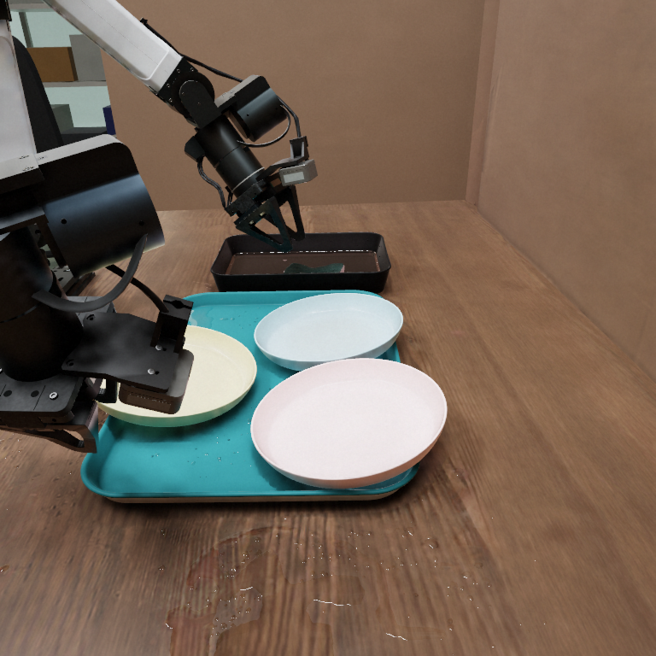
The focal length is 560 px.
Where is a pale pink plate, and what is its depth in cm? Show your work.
Location: (320, 412)
Edges: (251, 423), (445, 423)
Size in pixels = 445 - 251 = 194 px
True size: about 18.2 cm
Distance = focal length * true size / size in pixels = 560 * 18.2 / 194 = 52.5 cm
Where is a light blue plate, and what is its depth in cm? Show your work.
Location: (341, 321)
Edges: (255, 342), (403, 316)
Size in pixels = sqrt((403 - 255)^2 + (342 - 316)^2) = 150 px
True size: about 18.5 cm
Distance = focal length * true size / size in pixels = 560 * 18.5 / 150 = 69.1 cm
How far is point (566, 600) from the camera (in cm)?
38.5
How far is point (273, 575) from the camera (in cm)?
40.6
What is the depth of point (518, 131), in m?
0.968
